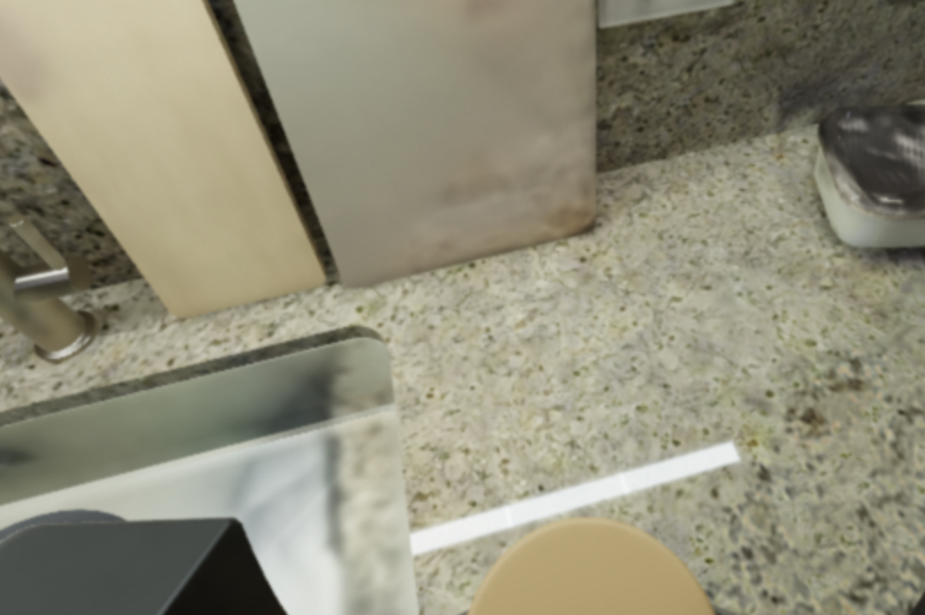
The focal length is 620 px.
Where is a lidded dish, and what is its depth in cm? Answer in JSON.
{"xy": [920, 193], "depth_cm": 50.5}
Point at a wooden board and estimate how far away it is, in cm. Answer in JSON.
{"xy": [175, 135], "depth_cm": 44.1}
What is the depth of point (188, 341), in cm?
53.5
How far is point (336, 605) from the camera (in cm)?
53.1
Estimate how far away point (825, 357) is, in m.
0.489
